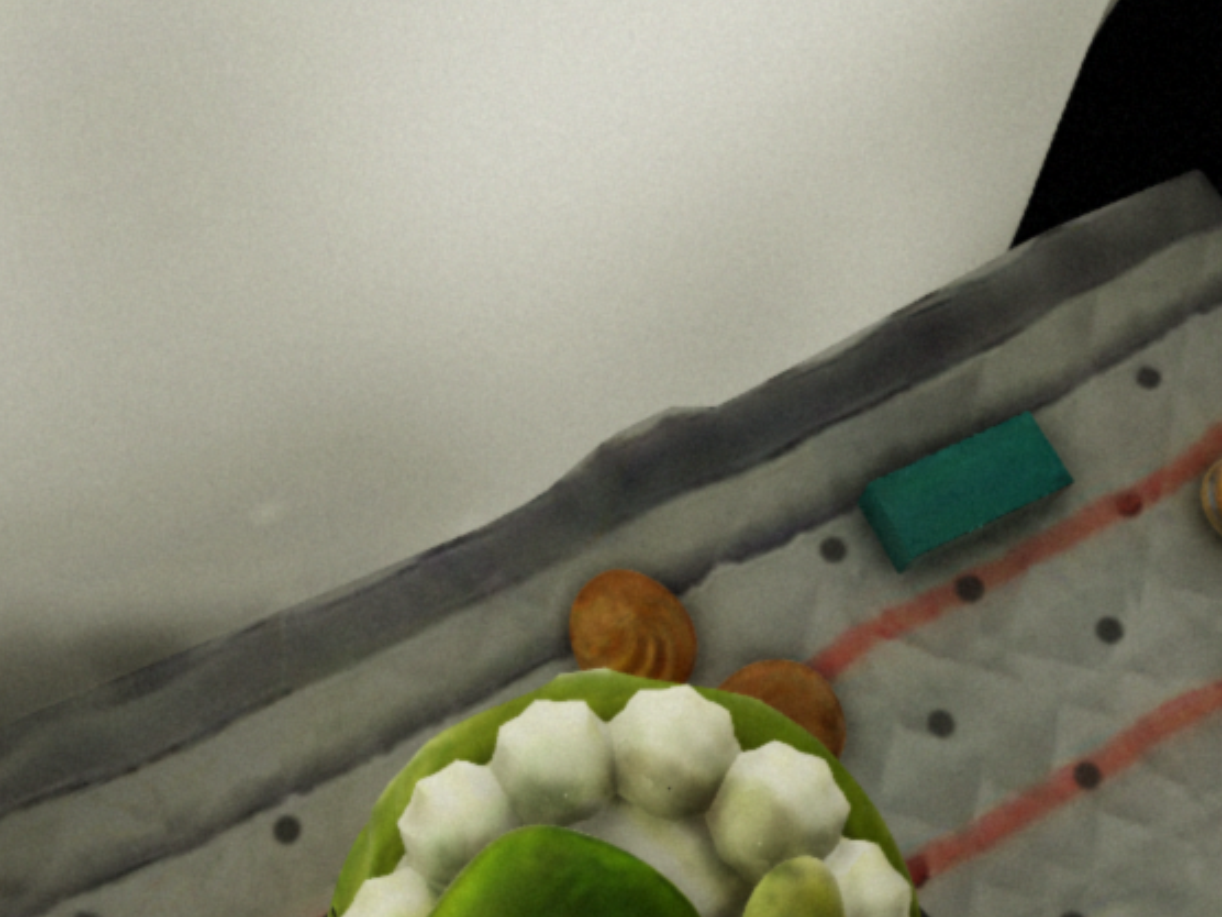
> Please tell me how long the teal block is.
6.2 cm
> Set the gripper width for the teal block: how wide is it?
3.1 cm
